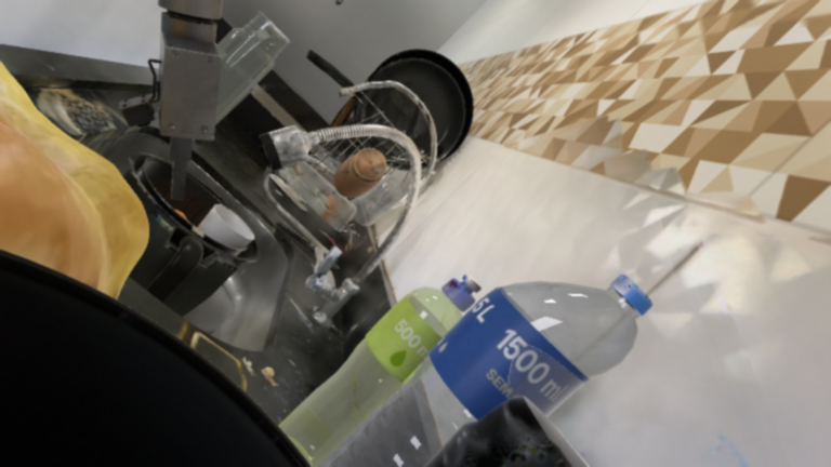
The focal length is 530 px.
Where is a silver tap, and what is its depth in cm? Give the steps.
Location: (350, 290)
Opposite edges: (316, 319), (347, 278)
Size in the image = √((347 - 316)² + (319 - 278)²) = 51 px
Physical size ≈ 7.8 cm
Depth = focal length × physical size / size in the image = 530 × 7.8 / 51 = 81.1 cm
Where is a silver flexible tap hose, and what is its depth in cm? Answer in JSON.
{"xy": [297, 149], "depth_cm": 61.1}
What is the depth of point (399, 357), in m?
0.453
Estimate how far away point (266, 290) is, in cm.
95.1
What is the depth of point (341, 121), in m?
1.470
